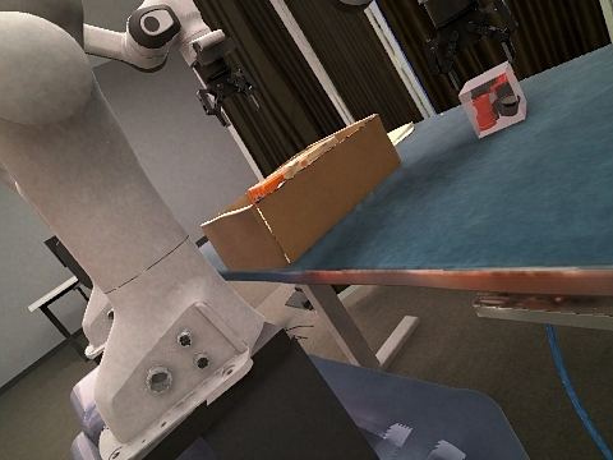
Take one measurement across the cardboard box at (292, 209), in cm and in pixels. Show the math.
Real span ≈ 43.1 cm
Edge pixels: (223, 261), (389, 138)
Span in the image = √((389 − 223)² + (261 − 138)²) = 207 px
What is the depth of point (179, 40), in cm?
95.1
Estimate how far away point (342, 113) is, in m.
1.80
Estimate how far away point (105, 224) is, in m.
0.40
